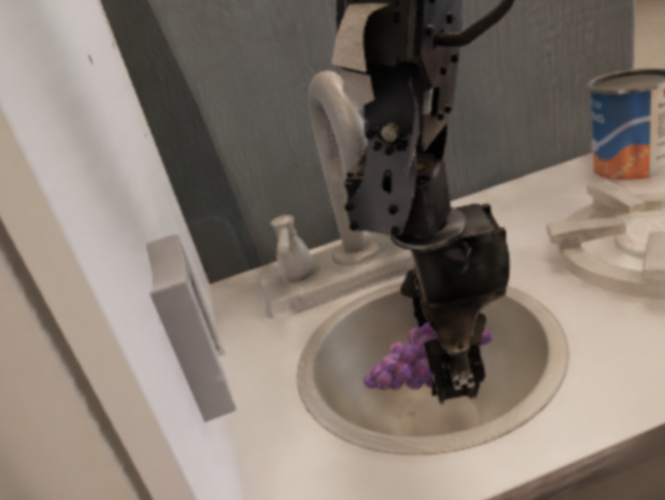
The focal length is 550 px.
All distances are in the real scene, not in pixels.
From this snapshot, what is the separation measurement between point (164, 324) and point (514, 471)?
0.167 m

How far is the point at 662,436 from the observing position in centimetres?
25.7

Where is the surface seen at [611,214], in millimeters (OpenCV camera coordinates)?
(214, -28, 421)

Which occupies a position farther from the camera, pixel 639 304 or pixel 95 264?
pixel 639 304

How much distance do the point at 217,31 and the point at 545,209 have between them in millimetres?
311

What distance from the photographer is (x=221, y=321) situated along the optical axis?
424mm

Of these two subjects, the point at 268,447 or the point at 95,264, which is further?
the point at 268,447

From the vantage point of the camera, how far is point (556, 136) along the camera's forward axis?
59.0 cm

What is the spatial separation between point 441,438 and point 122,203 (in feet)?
0.609

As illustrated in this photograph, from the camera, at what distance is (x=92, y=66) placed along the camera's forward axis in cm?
25.9

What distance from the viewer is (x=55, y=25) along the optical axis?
0.674ft

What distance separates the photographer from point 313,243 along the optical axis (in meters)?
0.562

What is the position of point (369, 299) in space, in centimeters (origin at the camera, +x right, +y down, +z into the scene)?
(2.7, 3.6, 40.0)

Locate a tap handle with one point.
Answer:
[293,270]

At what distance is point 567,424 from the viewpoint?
26.5cm

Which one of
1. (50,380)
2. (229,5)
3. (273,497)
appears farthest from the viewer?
(229,5)

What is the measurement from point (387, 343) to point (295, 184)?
0.197 metres

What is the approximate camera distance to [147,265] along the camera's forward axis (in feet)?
0.747
